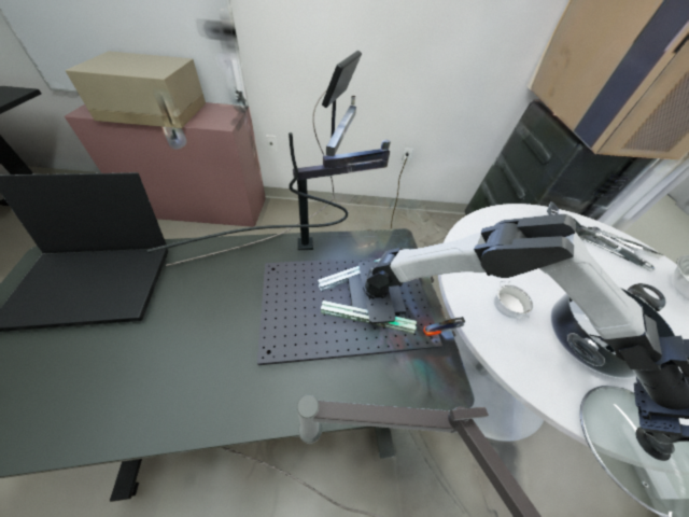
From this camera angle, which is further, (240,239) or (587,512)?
(587,512)

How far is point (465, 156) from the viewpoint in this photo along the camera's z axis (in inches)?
75.80

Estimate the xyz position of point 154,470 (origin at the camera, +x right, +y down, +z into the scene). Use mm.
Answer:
(-746, 830, 1105)

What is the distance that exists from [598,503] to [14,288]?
7.016ft

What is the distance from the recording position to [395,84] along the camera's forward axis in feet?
5.312

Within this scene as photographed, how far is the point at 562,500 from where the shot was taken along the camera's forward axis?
1.126 metres

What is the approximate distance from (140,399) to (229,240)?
0.481m

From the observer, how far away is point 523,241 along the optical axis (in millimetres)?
440

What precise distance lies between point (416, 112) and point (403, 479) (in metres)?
1.894

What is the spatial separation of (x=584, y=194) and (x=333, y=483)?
1.708m

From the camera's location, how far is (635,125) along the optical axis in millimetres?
1015

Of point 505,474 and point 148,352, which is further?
point 148,352

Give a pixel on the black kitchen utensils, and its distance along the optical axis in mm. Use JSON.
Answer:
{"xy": [646, 267], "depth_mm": 975}

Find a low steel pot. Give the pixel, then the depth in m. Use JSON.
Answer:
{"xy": [504, 302], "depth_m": 0.852}

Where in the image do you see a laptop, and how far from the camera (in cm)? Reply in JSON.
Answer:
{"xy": [76, 289], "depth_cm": 74.6}

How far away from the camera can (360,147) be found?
6.271 feet

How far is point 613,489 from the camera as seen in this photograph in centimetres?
116.0

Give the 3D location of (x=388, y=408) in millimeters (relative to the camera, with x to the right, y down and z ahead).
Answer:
(70, 240, 451)

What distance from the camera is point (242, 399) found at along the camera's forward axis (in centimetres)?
61.6

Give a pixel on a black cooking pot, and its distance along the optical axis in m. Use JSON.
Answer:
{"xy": [612, 366], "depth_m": 0.672}

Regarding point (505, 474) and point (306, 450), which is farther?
point (306, 450)
